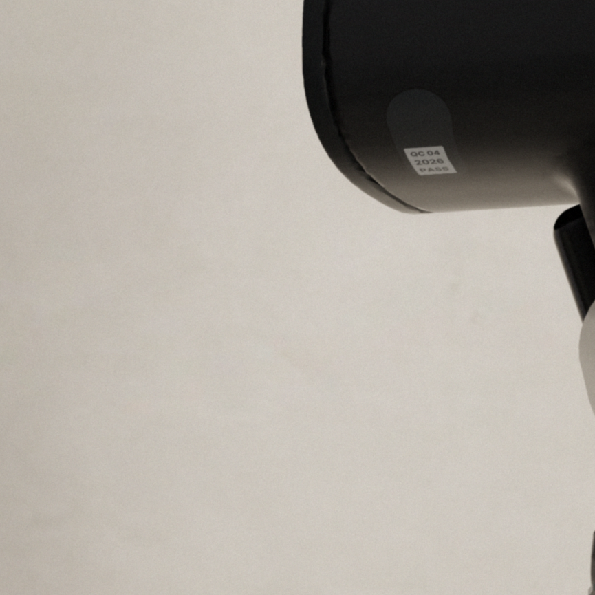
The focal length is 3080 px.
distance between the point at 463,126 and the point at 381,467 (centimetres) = 15.1
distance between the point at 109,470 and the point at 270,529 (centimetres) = 3.7
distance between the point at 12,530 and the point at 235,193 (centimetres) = 8.8
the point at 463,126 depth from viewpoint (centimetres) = 51.4
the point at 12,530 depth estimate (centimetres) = 65.1
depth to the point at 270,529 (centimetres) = 64.7
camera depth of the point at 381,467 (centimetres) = 65.0
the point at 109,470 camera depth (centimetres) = 65.3
